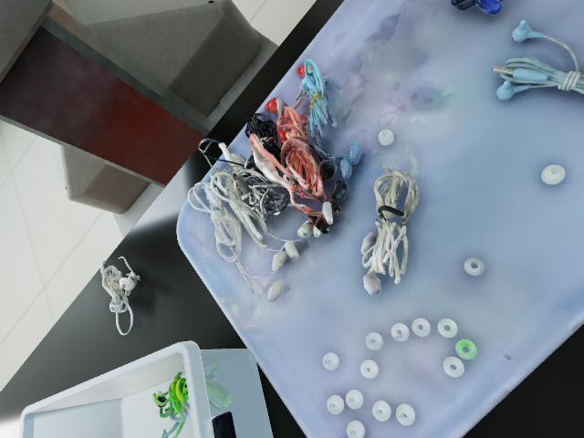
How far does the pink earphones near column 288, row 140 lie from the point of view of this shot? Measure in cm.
Roughly 24.8 centimetres
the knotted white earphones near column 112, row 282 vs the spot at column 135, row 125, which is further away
The spot at column 135, row 125
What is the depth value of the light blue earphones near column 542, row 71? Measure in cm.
Roughly 19.3 centimetres
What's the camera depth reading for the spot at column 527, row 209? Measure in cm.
Roughly 19.0 centimetres
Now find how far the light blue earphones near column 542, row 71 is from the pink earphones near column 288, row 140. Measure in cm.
Roughly 16.2 centimetres
